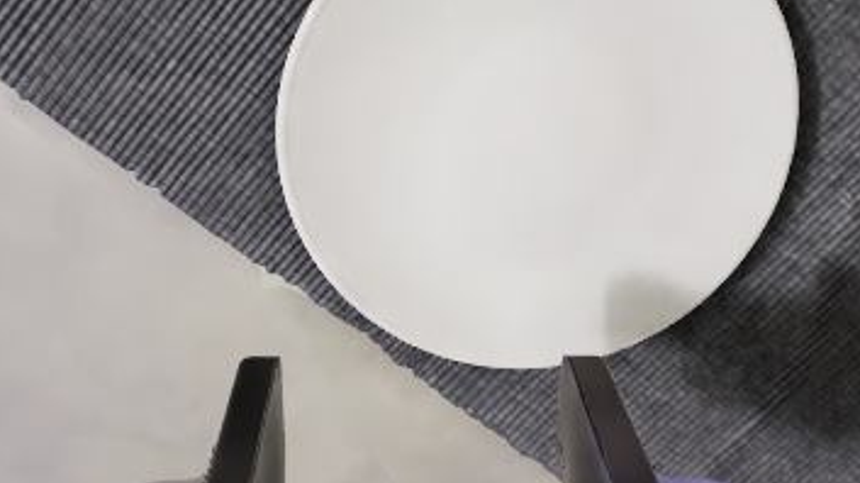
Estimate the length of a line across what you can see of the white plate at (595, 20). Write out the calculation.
True size ≈ 13.9 cm
Edges: (275, 117), (798, 117)
Size in pixels = 798 − 275 = 523 px
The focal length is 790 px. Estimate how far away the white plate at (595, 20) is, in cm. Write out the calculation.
Depth = focal length × true size ÷ size in pixels = 790 × 13.9 ÷ 523 = 21.0 cm
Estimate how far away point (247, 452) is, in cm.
10.9
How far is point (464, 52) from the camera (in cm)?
21.4
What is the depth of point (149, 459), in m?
0.263
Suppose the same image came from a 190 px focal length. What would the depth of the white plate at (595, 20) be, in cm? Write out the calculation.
Depth = focal length × true size ÷ size in pixels = 190 × 13.9 ÷ 523 = 5.0 cm
